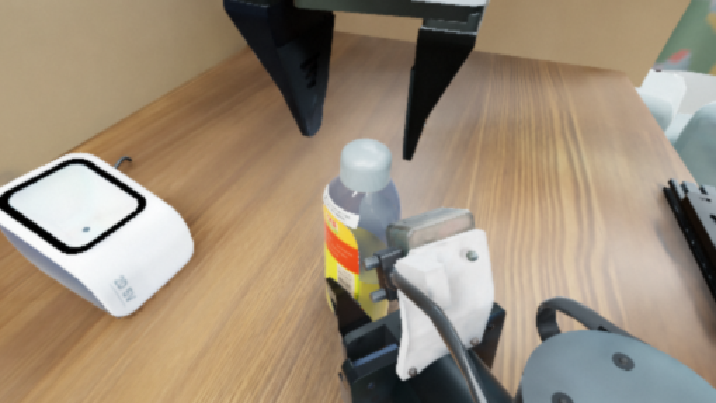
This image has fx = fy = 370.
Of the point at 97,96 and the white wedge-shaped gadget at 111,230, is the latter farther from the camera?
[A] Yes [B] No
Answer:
[B]
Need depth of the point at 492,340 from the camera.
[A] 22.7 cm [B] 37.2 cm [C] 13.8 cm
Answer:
[A]
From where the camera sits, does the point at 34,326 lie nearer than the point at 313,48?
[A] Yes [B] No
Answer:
[B]
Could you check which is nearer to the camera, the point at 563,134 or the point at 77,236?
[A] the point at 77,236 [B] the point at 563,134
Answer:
[A]
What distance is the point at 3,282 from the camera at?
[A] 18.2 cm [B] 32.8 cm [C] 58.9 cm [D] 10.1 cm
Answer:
[B]
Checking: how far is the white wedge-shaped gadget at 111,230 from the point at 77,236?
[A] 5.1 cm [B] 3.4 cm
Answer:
[A]
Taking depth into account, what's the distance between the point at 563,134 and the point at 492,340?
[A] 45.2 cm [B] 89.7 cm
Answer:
[A]
